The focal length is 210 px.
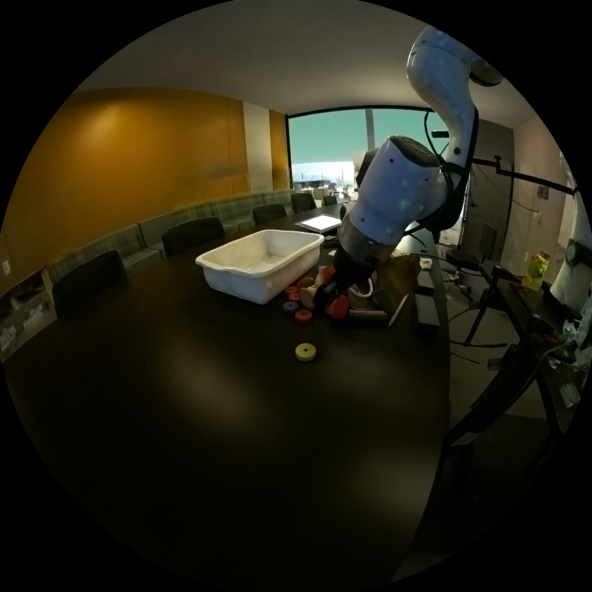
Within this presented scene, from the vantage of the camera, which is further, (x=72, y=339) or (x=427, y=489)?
(x=72, y=339)

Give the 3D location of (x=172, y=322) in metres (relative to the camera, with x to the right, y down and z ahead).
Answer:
(-0.314, 0.067, 0.463)

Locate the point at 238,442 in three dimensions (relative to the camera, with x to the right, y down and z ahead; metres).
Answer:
(-0.077, 0.196, 0.224)

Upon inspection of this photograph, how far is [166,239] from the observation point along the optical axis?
3.102ft

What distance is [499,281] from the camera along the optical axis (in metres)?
0.375

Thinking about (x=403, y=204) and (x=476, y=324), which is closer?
(x=403, y=204)

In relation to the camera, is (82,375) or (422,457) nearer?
(422,457)

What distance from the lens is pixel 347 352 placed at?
365 millimetres

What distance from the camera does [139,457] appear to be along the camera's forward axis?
0.175 meters

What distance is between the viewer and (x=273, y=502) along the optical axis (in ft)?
0.502

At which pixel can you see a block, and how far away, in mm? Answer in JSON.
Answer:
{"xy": [421, 302], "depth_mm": 440}

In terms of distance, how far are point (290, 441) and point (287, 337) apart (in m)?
0.214

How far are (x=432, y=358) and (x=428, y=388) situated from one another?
0.255 ft

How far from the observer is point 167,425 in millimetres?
232

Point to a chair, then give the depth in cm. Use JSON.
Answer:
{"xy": [451, 255], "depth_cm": 163.5}

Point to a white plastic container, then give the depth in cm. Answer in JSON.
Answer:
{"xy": [257, 258], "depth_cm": 74.8}

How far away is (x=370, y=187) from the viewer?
21.1 centimetres

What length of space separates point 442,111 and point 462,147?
72 millimetres

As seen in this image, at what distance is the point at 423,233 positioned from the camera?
1.204 m

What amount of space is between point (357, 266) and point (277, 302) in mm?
268
